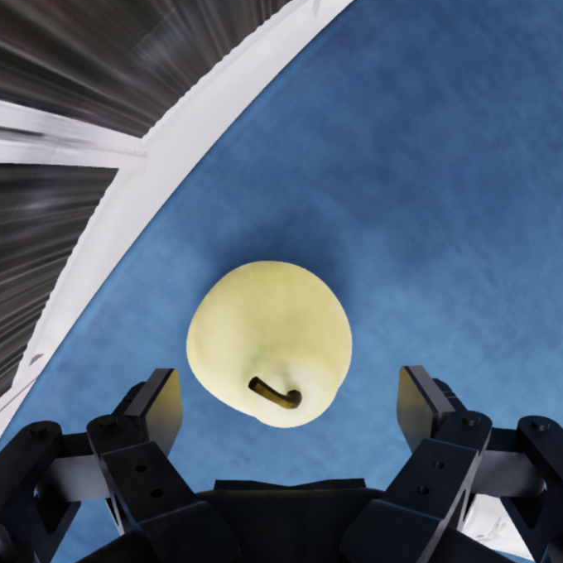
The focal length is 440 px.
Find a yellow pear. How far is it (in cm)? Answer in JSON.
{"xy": [287, 349], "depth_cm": 14.0}
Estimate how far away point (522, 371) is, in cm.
24.5
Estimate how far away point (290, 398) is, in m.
0.13
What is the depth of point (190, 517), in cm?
6.2
